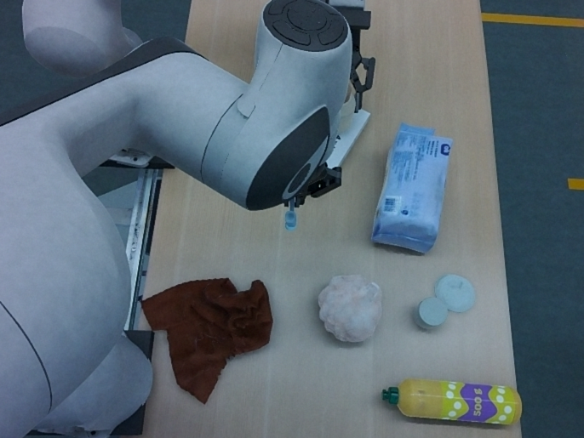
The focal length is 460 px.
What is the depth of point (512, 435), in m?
0.82
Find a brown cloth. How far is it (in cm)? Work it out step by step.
Position in the image: (203, 329)
Edge pixels: (169, 354), (270, 306)
Size in pixels = sqrt((270 - 169)**2 + (354 - 306)**2) = 112 px
Actual size ~ 19.6 cm
Distance from the camera = focal length * actual size / size in pixels = 460 * 19.6 / 112 = 80.5 cm
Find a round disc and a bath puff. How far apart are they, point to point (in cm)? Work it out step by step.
Round disc: pixel (455, 288), depth ~ 90.0 cm
Bath puff: pixel (363, 310), depth ~ 80.0 cm
Gap across the image ~ 19.1 cm
Depth gap = 90.0 - 80.0 = 10.0 cm
Straight-line distance = sqrt(gap across the image**2 + depth gap**2) = sqrt(19.1**2 + 10.0**2) = 21.6 cm
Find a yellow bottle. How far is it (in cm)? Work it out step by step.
Position in the image: (436, 394)
Edge pixels: (398, 396), (521, 406)
Size in pixels = sqrt((521 - 398)**2 + (406 - 396)**2) = 123 px
Actual size ~ 20.8 cm
Distance from the camera = focal length * actual size / size in pixels = 460 * 20.8 / 123 = 77.8 cm
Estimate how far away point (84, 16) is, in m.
0.57
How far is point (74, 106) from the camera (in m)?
0.30
